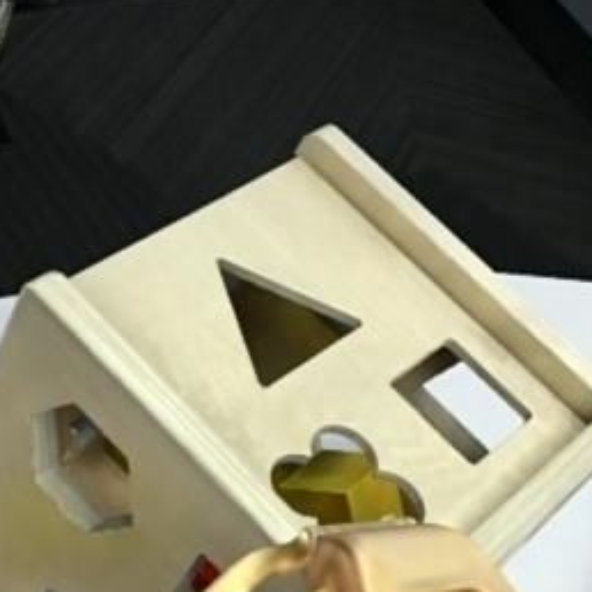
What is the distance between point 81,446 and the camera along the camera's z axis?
1.735 feet

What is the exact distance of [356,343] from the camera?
462 mm

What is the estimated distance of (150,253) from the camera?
17.76 inches

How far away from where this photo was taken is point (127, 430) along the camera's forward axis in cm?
40.6

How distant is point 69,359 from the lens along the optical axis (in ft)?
1.34

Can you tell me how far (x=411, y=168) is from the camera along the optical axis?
1999 mm

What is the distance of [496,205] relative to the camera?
2.02 meters

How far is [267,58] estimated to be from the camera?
2.03 meters

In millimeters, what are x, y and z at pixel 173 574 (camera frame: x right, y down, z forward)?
(-34, 77, 418)

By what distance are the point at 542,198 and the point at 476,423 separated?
145.2 centimetres

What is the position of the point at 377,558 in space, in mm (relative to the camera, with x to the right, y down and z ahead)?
(14, 44, 260)

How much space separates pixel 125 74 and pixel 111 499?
1.41m
